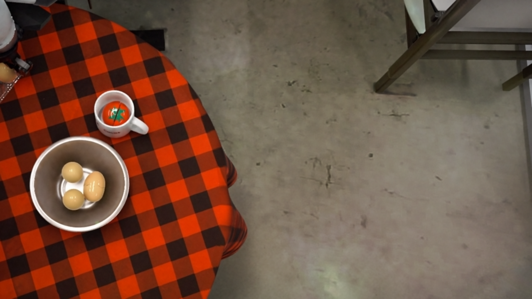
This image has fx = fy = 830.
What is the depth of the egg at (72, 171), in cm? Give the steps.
Real span: about 4.5 cm
Opposite edges: (72, 161), (72, 183)
Apparent span = 183 - 161 = 22 px
Depth = focal length * real span / apparent span = 830 * 4.5 / 22 = 169.8 cm
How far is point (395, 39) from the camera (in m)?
2.782
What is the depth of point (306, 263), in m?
2.583
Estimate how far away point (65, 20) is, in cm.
186.3
